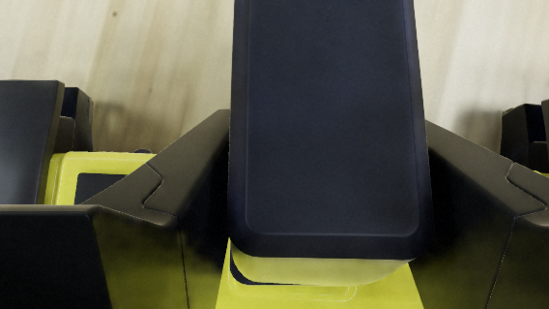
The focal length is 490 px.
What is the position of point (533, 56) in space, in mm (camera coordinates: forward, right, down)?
(198, 100, -38)

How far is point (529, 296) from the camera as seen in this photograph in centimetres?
6.1

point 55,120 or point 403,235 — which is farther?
point 55,120

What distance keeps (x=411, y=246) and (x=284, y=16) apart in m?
0.040

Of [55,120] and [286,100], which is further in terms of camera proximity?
[55,120]

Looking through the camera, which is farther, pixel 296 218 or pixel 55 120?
pixel 55 120

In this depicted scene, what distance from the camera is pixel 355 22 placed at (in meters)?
0.079

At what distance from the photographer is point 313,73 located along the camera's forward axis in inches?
3.01

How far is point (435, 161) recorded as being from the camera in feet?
0.270

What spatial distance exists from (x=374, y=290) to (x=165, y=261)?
0.106 metres

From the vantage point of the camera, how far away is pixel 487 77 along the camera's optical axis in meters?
0.198

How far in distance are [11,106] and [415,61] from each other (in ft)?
0.443

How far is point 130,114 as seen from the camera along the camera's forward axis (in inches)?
7.68

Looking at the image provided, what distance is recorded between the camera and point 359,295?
150 mm

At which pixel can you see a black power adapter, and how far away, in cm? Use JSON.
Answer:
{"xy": [352, 38], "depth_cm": 7.8}

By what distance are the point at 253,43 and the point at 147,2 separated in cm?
13.6

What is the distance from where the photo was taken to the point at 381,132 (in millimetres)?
74

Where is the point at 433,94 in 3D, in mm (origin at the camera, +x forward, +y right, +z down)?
(197, 62, -23)
